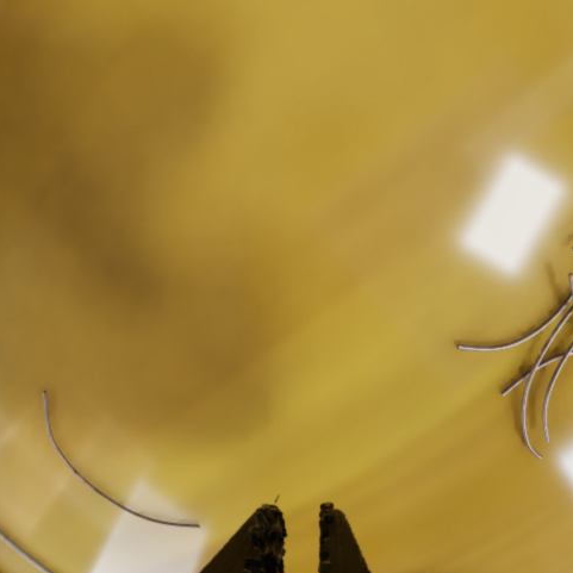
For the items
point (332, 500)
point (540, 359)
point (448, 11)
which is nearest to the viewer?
point (448, 11)

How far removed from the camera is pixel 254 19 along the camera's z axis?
0.090 meters

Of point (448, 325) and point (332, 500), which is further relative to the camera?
point (332, 500)

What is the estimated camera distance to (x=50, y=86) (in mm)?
102

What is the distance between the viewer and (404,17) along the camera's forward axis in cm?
8.5

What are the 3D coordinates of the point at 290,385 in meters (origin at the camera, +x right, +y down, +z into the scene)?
(0.001, 0.029, 0.122)

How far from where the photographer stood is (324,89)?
0.308ft

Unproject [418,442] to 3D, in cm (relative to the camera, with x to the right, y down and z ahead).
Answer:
(4.1, 5.1, 12.5)

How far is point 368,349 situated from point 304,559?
106mm

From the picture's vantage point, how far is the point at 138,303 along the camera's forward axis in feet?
0.393

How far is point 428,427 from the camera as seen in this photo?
0.402ft

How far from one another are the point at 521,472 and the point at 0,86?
0.721ft

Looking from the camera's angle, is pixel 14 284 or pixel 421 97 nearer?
pixel 421 97

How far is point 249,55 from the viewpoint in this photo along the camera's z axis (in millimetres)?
93

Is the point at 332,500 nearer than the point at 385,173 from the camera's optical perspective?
No

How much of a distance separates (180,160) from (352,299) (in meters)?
0.058

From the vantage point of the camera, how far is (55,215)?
114 mm

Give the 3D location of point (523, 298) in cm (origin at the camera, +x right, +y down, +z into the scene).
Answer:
(6.6, 0.5, 10.5)

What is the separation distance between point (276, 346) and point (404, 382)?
3.8 cm

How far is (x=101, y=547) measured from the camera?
0.172 metres

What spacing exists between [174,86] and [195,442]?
4.33 inches

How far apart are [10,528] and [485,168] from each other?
11.52 inches

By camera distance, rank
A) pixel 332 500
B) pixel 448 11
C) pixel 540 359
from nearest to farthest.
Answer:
pixel 448 11 → pixel 540 359 → pixel 332 500
